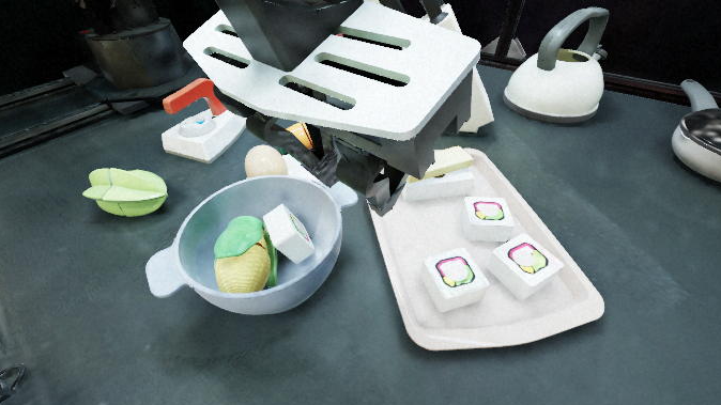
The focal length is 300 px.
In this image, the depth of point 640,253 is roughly 26.0 cm.
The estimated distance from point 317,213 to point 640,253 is 28.5 cm.
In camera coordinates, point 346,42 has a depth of 11.8 cm.
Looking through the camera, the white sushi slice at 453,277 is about 21.8 cm away.
